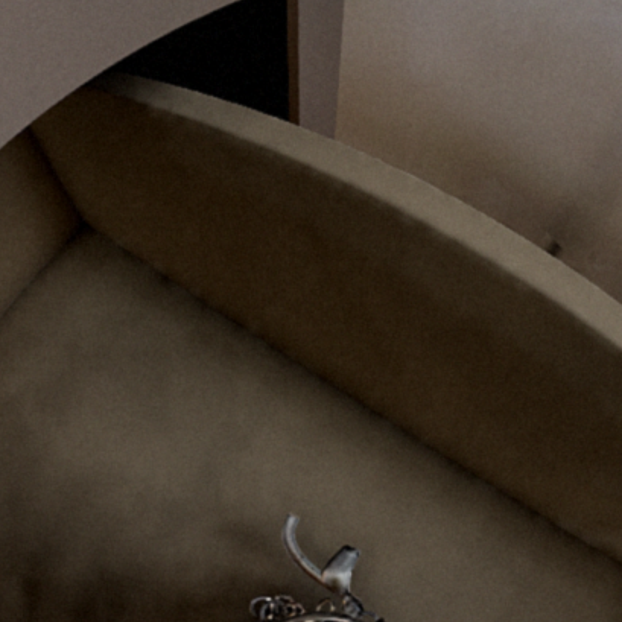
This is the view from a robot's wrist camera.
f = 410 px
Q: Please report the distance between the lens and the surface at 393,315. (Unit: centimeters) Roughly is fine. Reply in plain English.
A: The surface at 393,315 sits about 9 cm away.
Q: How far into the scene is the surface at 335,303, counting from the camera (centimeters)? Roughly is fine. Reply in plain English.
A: Roughly 10 cm from the viewpoint.
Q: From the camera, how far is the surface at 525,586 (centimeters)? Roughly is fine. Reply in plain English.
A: 12 cm, roughly.
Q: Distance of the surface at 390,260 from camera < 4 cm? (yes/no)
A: no
